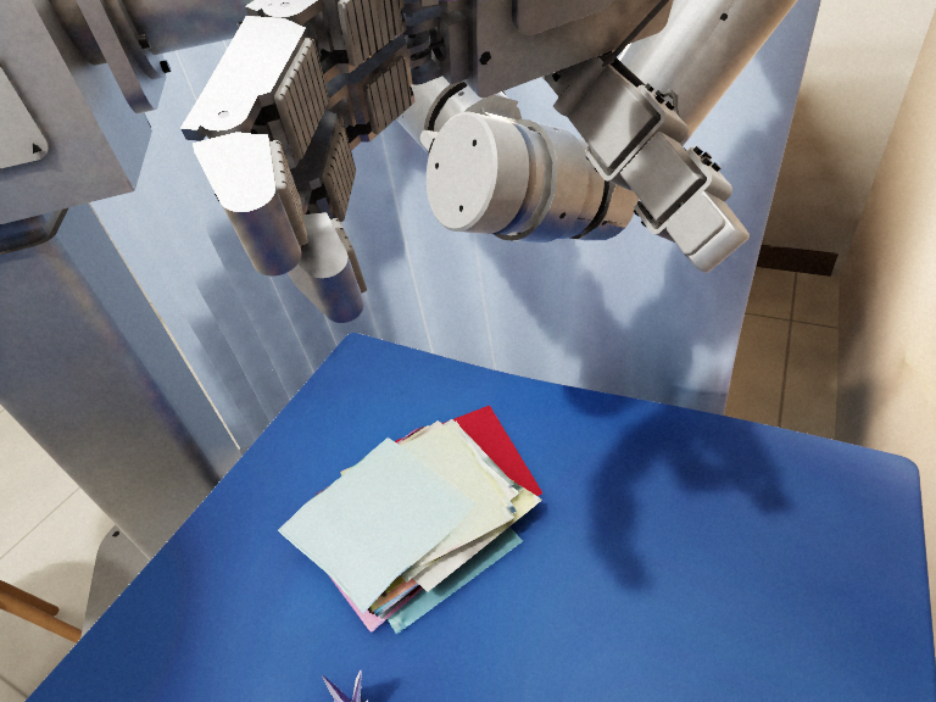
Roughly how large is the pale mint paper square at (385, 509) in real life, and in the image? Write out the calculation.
True span ≈ 13.9 cm
Opposite edges: (324, 571), (427, 468)
Span in pixels = sqrt((427 - 324)^2 + (571 - 468)^2) = 146 px
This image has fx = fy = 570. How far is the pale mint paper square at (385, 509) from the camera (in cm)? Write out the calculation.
Distance from the camera = focal length * true span / span in pixels = 570 * 13.9 / 146 = 54.3 cm
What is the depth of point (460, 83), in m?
0.431
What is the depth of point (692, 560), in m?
0.527
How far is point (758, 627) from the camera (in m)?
0.477
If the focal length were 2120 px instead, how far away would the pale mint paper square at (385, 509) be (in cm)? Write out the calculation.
Distance from the camera = focal length * true span / span in pixels = 2120 * 13.9 / 146 = 201.8 cm
